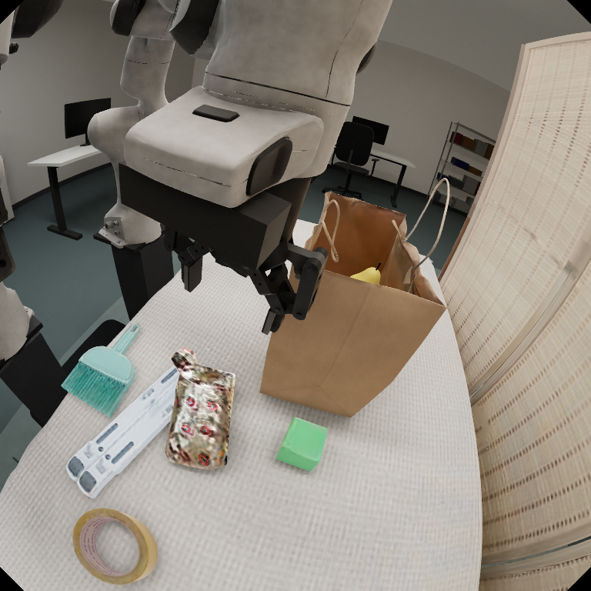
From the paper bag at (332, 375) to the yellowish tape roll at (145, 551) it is 32.5 cm.
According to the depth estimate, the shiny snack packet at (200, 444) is 31.4 cm from the camera.
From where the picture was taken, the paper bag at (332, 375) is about 34.5 cm away.
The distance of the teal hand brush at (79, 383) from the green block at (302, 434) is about 37.5 cm.
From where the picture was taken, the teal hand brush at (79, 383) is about 35.0 cm away.
